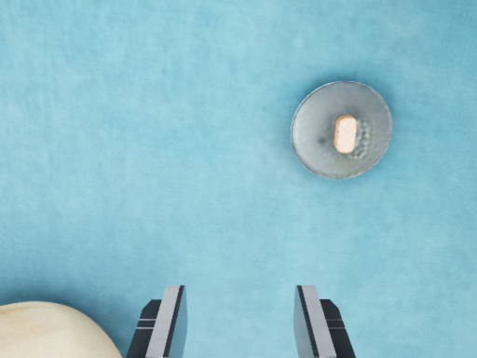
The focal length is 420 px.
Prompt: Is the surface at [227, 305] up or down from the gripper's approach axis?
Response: Down

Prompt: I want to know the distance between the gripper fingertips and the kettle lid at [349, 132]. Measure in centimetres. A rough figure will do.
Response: 14 centimeters

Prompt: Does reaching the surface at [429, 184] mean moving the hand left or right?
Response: Right

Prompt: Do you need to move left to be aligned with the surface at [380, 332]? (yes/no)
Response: No

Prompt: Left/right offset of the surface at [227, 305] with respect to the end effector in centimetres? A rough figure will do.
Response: Left: 1 centimeter

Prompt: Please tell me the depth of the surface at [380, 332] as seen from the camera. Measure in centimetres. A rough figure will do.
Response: 34 centimeters

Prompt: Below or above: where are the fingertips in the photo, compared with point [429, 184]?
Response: Below

